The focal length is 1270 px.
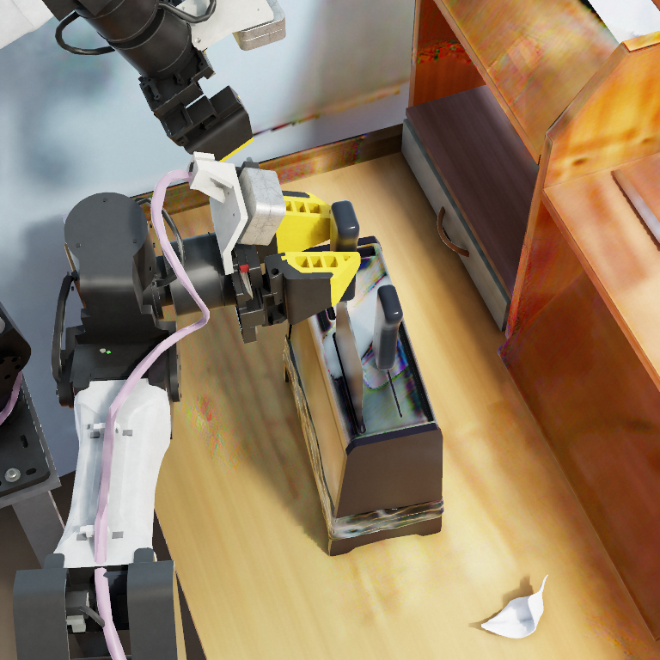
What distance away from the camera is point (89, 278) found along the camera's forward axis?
0.848 m

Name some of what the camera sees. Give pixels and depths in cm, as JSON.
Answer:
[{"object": "drawer", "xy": [451, 220], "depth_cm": 139.4}, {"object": "white paper tissue", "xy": [509, 624], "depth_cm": 117.3}, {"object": "silver honing rod", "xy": [641, 206], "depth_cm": 110.5}, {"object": "black handled knife", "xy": [353, 372], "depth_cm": 102.9}]

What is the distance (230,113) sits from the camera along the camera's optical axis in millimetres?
1045

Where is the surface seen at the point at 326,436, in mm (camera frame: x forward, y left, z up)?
(1146, 3, -96)

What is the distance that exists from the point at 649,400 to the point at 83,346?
22.05 inches

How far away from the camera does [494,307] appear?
134.9 cm

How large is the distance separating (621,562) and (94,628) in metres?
0.608

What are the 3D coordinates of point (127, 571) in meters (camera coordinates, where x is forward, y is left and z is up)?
(0.735, 0.117, -0.140)

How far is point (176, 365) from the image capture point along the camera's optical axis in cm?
91.1

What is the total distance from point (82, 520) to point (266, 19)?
0.462 metres

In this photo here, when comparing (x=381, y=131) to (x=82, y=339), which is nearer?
(x=82, y=339)

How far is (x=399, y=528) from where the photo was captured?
3.933 feet

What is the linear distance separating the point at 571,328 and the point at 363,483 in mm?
306

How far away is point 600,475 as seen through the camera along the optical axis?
4.040ft

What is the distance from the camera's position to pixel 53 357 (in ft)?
2.968

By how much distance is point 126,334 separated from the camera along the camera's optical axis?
924 millimetres

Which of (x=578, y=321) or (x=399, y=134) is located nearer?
(x=578, y=321)

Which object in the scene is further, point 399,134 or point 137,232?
point 399,134
